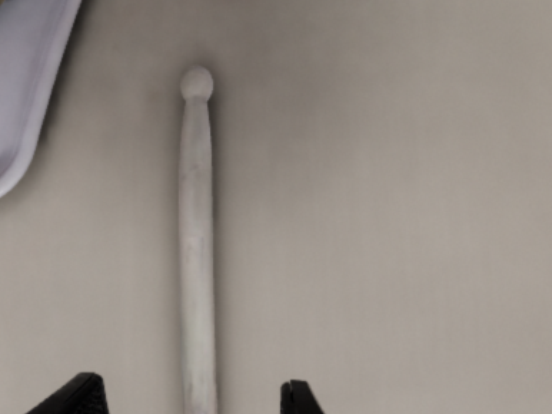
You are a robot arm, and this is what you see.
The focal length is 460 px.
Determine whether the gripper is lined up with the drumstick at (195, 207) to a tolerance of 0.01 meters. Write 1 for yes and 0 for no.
0

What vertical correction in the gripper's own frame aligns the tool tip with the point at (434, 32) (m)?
up: 0.115 meters

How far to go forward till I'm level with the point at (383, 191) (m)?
0.112 meters

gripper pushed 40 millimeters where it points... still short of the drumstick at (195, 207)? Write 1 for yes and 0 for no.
1

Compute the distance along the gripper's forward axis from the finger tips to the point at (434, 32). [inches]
6.1 inches

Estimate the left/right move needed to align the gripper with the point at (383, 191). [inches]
right: 3.0 inches

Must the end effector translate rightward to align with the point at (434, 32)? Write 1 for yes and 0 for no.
1

